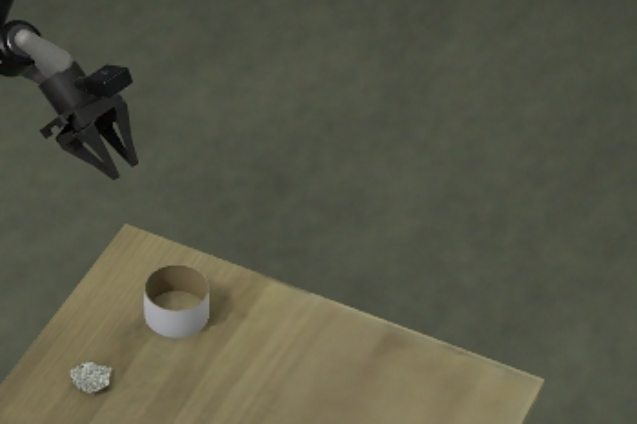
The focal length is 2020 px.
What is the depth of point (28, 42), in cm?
241.3
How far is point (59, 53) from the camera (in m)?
2.441
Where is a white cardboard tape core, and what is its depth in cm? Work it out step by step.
Pixel: (153, 286)
Edges: (176, 264), (176, 338)
Span in the image = 338 - 264 = 74 px
Real span ~ 9.5 cm
Distance = focal length * real span / span in the image = 2020 * 9.5 / 74 = 259.3 cm
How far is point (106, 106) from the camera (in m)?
2.462
